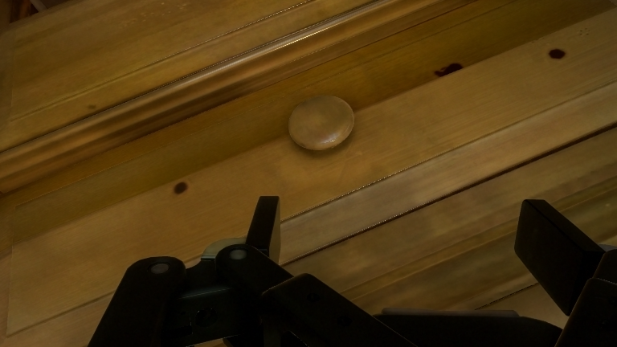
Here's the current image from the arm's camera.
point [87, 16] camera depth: 0.433 meters.
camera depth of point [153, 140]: 0.347 meters.
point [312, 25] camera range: 0.373 meters.
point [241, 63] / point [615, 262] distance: 0.297 meters.
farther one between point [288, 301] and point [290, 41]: Point [290, 41].
